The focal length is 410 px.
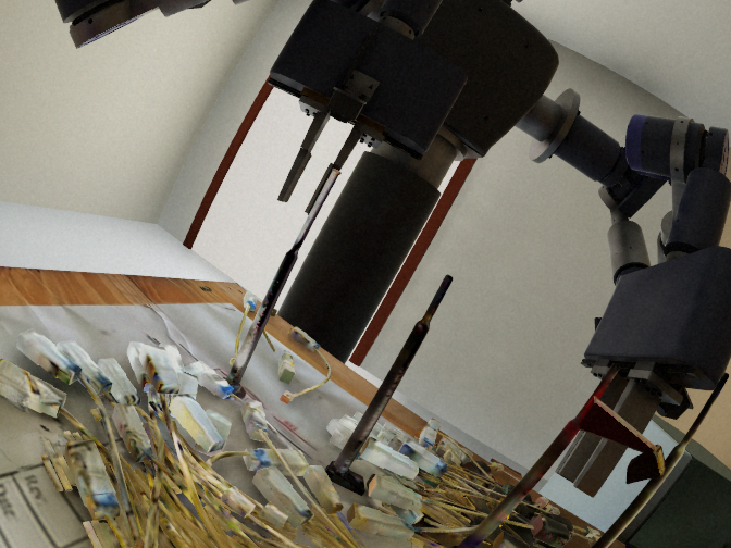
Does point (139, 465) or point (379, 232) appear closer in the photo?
point (139, 465)

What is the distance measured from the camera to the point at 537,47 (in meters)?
0.60

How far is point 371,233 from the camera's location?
0.66 metres

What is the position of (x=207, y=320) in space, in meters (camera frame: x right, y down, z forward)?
(-0.126, 0.036, 0.308)

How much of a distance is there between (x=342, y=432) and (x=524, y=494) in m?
0.12

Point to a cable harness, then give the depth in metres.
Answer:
(437, 464), 0.210 metres

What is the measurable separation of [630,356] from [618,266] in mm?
471

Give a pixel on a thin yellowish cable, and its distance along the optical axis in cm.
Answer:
(297, 337), 36.8 cm

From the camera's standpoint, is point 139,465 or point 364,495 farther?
point 364,495

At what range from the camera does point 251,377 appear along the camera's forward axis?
26.3 centimetres

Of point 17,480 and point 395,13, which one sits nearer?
point 17,480

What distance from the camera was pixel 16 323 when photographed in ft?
0.53

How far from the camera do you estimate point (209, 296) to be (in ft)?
1.17

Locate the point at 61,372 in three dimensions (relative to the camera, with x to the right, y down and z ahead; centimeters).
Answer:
(-13.6, 4.3, 14.3)

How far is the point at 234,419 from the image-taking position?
208mm

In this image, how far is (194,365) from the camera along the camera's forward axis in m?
0.22

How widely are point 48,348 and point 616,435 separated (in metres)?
0.27

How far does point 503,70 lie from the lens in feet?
1.98

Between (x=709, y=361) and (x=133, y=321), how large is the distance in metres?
0.36
